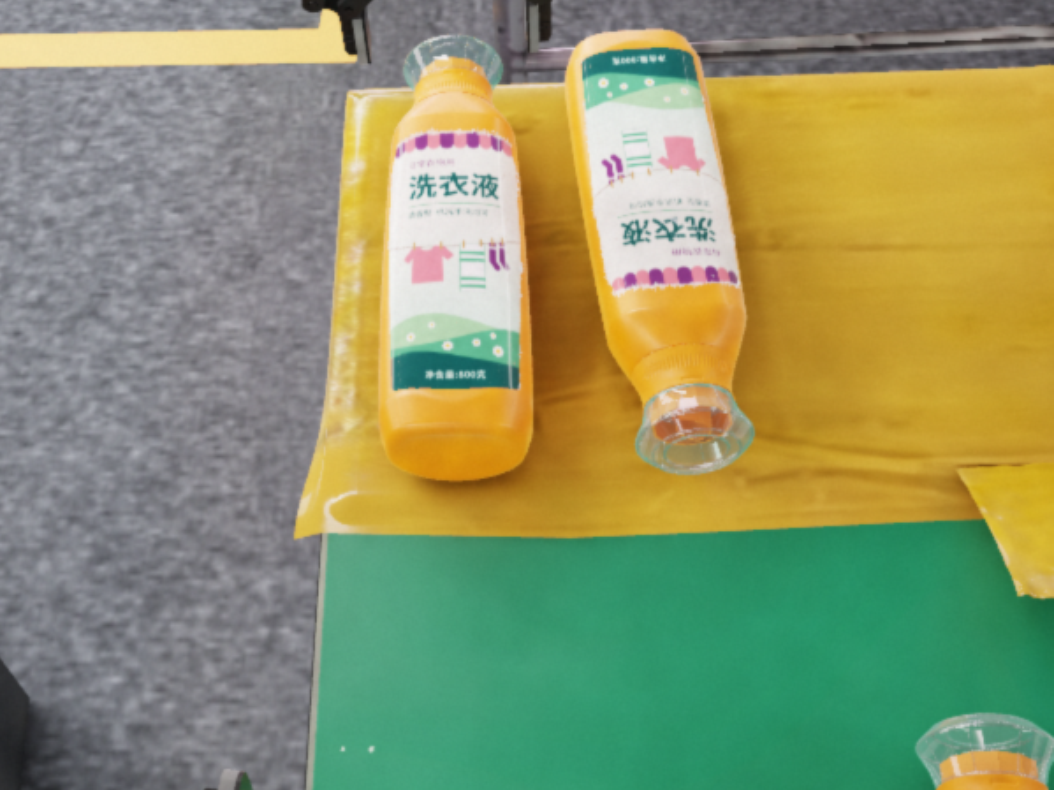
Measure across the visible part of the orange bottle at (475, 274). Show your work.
Actual span ≈ 8.4 cm
Edge pixels: (381, 274), (527, 274)
Span in the image = 527 - 381 = 146 px
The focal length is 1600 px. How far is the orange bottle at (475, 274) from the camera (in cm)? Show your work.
Distance from the camera = focal length × actual span / span in the image = 1600 × 8.4 / 146 = 92.1 cm
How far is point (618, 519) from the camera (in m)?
0.885
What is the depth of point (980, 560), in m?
0.852
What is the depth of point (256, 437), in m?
1.747
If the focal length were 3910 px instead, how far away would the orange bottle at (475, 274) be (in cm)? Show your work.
Distance from the camera = focal length × actual span / span in the image = 3910 × 8.4 / 146 = 225.0 cm
